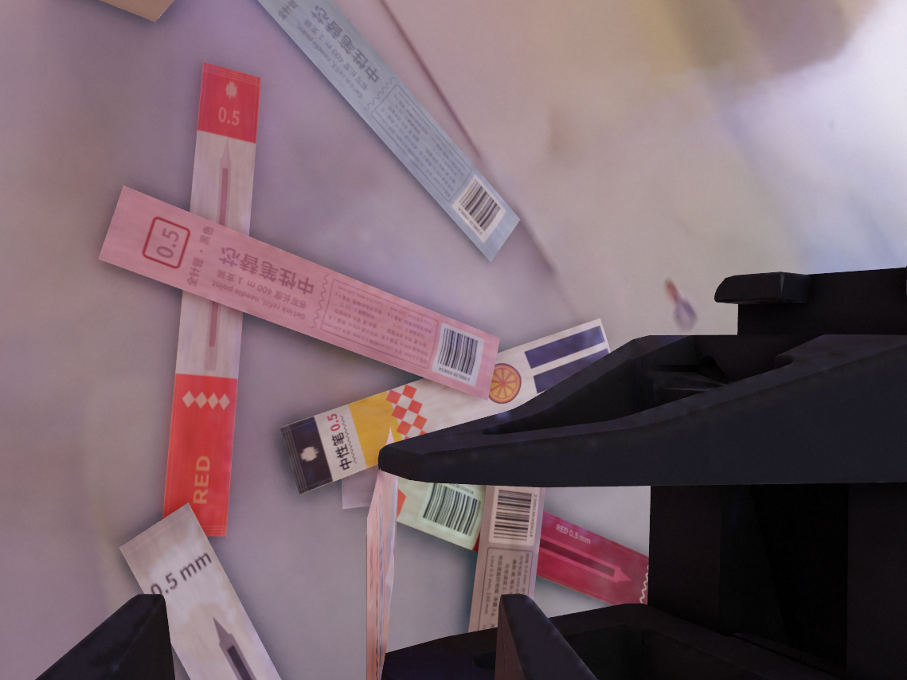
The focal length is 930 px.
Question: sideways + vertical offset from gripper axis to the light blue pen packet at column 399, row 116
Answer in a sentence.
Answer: You'd move 0.008 metres right and 0.019 metres down.

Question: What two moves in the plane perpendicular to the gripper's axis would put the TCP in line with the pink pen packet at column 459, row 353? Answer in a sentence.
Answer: Move 0.033 metres right and 0.108 metres down.

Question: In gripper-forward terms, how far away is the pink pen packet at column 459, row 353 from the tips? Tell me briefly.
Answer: 0.268 metres.

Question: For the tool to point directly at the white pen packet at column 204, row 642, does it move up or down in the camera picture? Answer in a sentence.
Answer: I'd say down.

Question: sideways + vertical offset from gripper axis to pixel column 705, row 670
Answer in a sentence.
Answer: Adjust 0.058 metres right and 0.046 metres down.

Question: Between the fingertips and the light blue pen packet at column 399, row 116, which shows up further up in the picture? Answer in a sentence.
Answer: The light blue pen packet at column 399, row 116 is further up in the picture.

